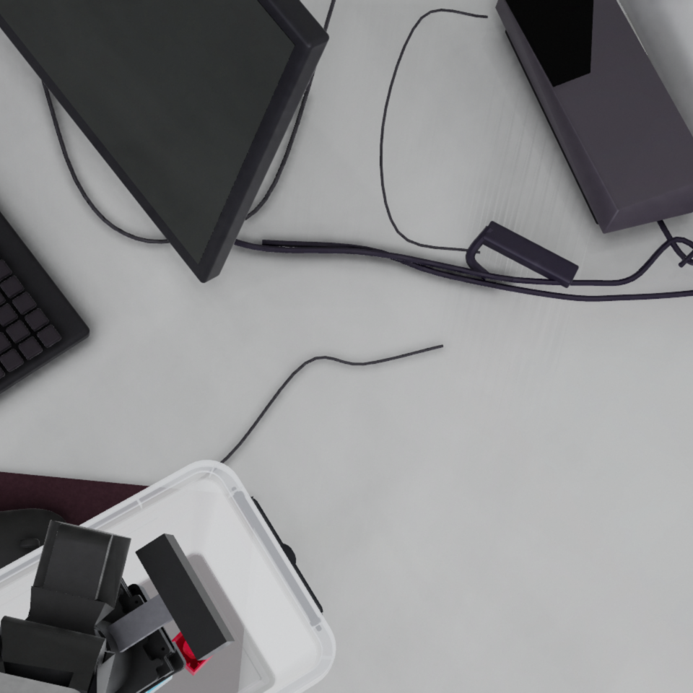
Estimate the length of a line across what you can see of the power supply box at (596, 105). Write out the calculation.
Real size ≈ 11.8 cm
Edge pixels: (550, 127), (659, 76)
Size in pixels = √((659 − 550)² + (127 − 76)²) = 120 px
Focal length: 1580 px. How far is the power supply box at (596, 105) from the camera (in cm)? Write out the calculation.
Depth = focal length × real size ÷ size in pixels = 1580 × 11.8 ÷ 120 = 155.4 cm
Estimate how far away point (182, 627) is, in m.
1.122
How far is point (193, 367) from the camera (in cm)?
142.4
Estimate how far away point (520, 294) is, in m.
1.495
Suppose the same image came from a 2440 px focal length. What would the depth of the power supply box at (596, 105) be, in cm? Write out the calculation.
Depth = focal length × real size ÷ size in pixels = 2440 × 11.8 ÷ 120 = 239.9 cm
